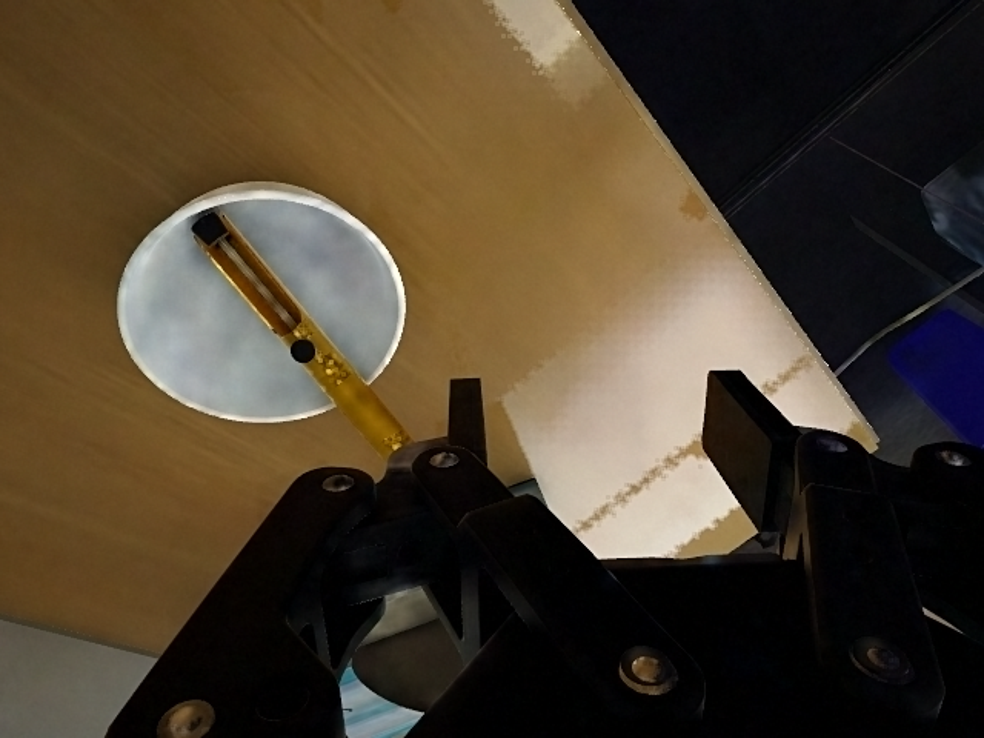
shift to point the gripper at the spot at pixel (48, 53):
20.5 cm left / 8.6 cm up
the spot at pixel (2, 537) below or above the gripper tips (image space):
Below
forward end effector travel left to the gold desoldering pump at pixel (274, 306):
17.7 cm
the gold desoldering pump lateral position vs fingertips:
12.3 cm left
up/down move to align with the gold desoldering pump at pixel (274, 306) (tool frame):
2.8 cm down
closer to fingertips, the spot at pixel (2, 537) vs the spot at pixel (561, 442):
The spot at pixel (561, 442)
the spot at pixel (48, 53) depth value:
29.7 cm
